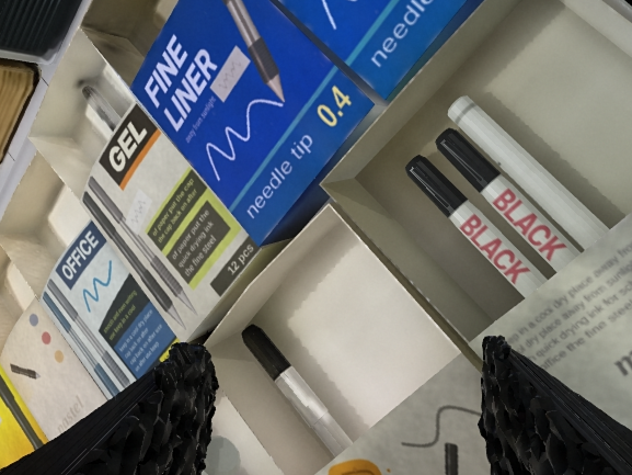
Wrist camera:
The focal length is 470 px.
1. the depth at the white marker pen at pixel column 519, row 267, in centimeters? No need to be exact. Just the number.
16
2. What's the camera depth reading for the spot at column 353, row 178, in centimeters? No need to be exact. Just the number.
20
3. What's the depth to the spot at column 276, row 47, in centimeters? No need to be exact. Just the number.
18
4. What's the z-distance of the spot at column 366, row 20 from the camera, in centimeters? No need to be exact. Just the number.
16
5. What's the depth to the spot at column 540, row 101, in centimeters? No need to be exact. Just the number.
16
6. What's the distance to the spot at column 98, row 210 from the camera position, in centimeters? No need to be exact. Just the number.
24
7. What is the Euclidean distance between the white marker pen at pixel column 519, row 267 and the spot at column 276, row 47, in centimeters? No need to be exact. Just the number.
12
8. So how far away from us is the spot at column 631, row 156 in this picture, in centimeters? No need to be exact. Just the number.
15
